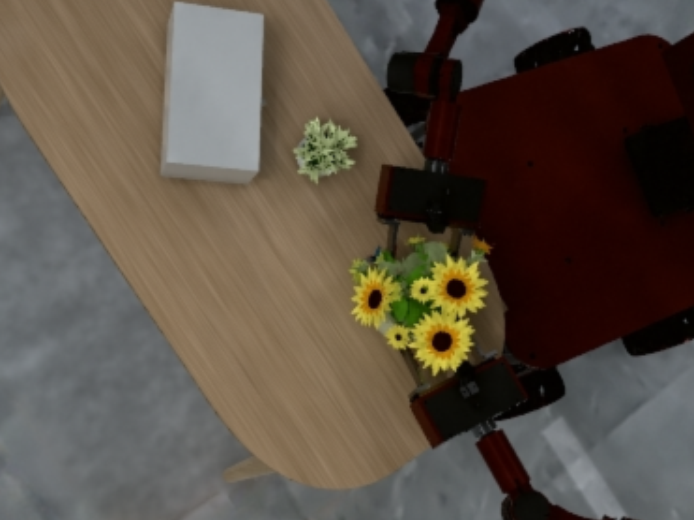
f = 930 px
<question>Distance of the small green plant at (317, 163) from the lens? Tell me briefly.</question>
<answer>1.44 m or so.</answer>
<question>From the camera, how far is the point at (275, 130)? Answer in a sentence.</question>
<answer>That's 1.48 m.</answer>
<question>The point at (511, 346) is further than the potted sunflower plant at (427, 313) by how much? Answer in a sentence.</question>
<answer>Depth difference is 0.30 m.</answer>
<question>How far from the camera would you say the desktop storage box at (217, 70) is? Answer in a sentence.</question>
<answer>Its depth is about 1.38 m.</answer>
